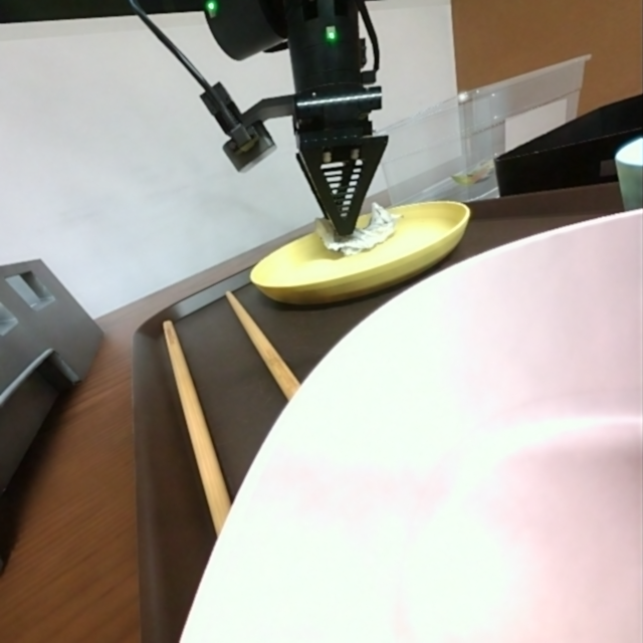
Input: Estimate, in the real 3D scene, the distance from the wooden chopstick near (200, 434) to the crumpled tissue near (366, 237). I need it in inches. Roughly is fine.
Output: 9
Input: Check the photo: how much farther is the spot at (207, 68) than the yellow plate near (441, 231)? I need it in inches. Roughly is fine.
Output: 9
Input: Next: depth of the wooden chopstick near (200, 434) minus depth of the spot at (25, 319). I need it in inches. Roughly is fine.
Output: -4
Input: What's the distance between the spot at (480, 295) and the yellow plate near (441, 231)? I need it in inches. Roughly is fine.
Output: 8
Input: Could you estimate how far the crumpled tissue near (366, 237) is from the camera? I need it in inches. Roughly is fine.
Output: 11
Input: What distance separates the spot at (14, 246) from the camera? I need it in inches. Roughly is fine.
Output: 15
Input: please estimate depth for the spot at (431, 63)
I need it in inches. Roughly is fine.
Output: 28
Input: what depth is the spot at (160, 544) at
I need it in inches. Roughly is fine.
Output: 3
